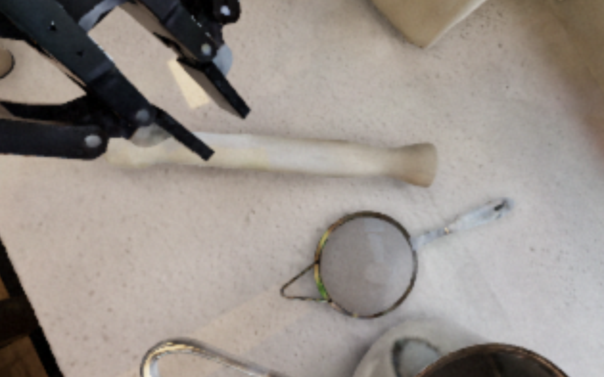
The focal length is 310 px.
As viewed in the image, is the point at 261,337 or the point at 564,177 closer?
the point at 261,337

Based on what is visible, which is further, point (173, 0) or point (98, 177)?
point (98, 177)

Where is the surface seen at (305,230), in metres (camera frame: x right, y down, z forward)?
(0.009, 0.039, 0.300)

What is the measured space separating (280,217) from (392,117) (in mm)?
154

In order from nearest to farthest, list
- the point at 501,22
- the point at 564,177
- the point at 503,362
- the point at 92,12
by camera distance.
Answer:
the point at 92,12
the point at 503,362
the point at 564,177
the point at 501,22

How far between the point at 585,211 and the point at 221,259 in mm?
397

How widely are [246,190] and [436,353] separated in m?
0.206

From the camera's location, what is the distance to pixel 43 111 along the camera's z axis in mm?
139

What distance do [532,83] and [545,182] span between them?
4.90 inches

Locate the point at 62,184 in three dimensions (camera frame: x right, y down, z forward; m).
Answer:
(-0.190, -0.005, 0.306)

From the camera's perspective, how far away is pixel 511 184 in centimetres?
30.6

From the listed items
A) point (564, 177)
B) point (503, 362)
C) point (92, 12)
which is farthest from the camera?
point (564, 177)

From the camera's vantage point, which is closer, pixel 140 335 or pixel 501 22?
pixel 140 335

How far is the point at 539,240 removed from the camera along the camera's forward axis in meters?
0.297

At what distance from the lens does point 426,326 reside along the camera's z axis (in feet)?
0.824

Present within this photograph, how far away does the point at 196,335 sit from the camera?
0.288 metres

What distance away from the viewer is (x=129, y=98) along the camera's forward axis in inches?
5.29

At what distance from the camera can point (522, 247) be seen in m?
0.296

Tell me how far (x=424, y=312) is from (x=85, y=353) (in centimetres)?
28.2

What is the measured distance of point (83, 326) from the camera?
29.0 centimetres

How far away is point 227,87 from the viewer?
0.164 metres

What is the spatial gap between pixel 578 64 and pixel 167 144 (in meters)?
0.478

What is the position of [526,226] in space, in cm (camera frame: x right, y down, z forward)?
(24.9, 4.3, 30.0)
